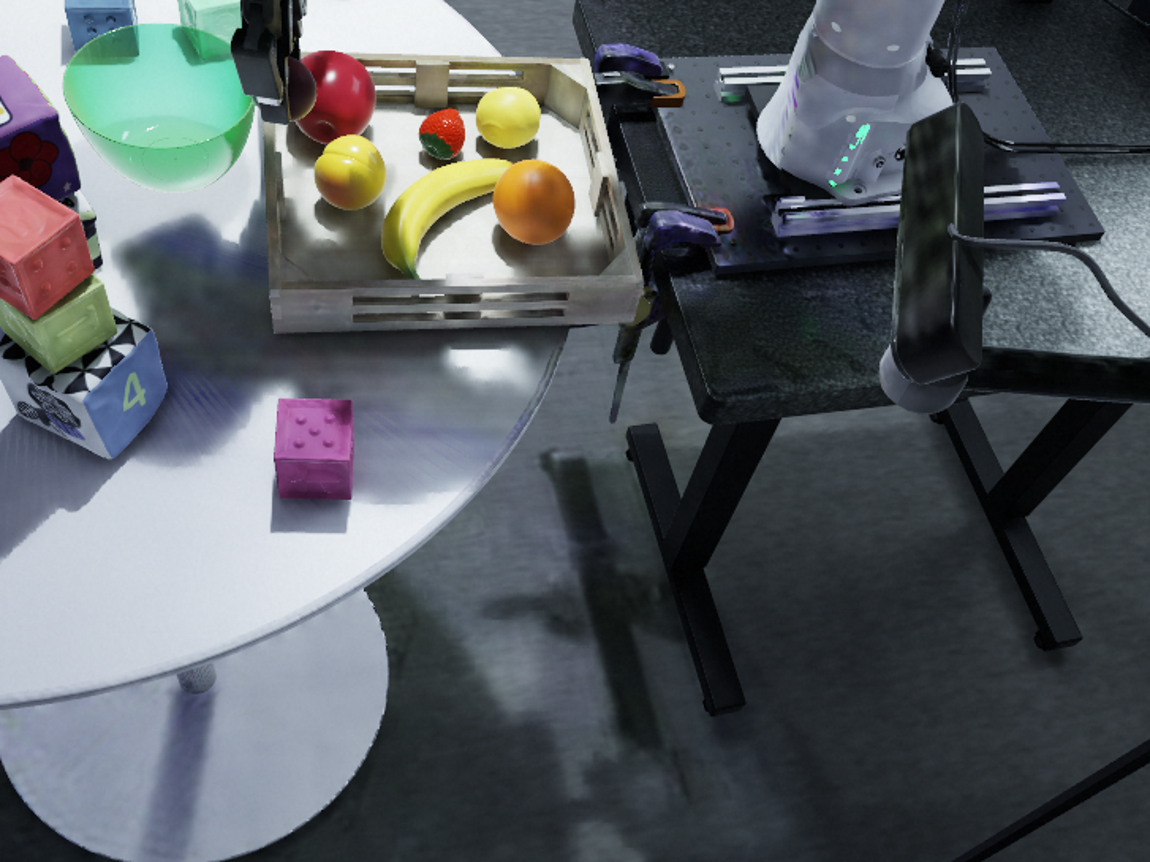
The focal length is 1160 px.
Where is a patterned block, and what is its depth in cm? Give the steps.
Position in the image: (103, 424)
Endpoints: (14, 407), (162, 369)
Apparent size = sqrt((162 - 14)^2 + (407 - 369)^2) = 153 px
Physical size ≈ 10.8 cm
Distance = focal length * physical size / apparent size = 1160 * 10.8 / 153 = 81.9 cm
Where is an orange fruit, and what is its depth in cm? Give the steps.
Position in the image: (521, 212)
Endpoints: (504, 172), (564, 232)
Apparent size = sqrt((564 - 504)^2 + (232 - 172)^2) = 85 px
Physical size ≈ 7.1 cm
Distance = focal length * physical size / apparent size = 1160 * 7.1 / 85 = 96.9 cm
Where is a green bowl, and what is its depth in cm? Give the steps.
Position in the image: (144, 75)
Endpoints: (128, 26), (196, 189)
Apparent size = sqrt((196 - 128)^2 + (189 - 26)^2) = 177 px
Physical size ≈ 15.2 cm
Distance = focal length * physical size / apparent size = 1160 * 15.2 / 177 = 99.6 cm
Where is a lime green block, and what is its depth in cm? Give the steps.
Position in the image: (84, 326)
Endpoints: (4, 332), (113, 318)
Apparent size = sqrt((113 - 4)^2 + (332 - 318)^2) = 110 px
Physical size ≈ 7.5 cm
Distance = focal length * physical size / apparent size = 1160 * 7.5 / 110 = 79.1 cm
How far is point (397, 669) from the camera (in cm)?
193.5
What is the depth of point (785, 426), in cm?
234.5
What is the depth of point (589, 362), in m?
2.346
